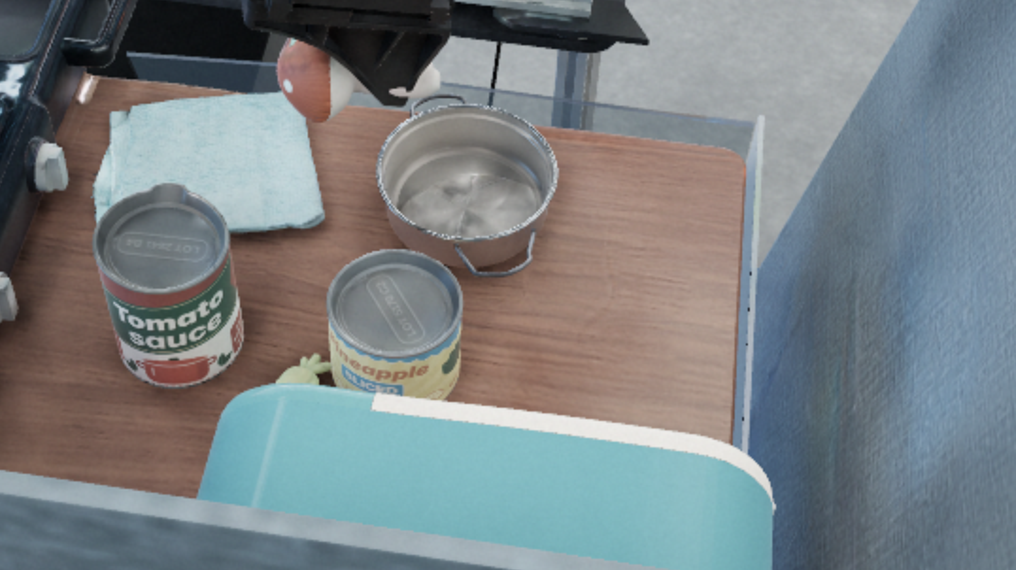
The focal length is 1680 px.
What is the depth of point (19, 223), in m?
0.91
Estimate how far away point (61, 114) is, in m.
0.97
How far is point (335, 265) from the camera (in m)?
0.91
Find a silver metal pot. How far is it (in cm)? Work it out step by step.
Pixel: (461, 165)
Endpoints: (377, 155), (547, 213)
Size in pixels = √((547 - 377)² + (213 - 155)²) = 180 px
Actual size ≈ 9.8 cm
Distance = focal length × actual size / size in pixels = 1680 × 9.8 / 180 = 91.5 cm
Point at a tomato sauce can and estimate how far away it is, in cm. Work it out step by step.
Pixel: (150, 246)
Endpoints: (147, 188), (198, 384)
Size in pixels = √((198 - 147)² + (384 - 188)²) = 203 px
Actual size ≈ 10.4 cm
Distance = focal length × actual size / size in pixels = 1680 × 10.4 / 203 = 86.1 cm
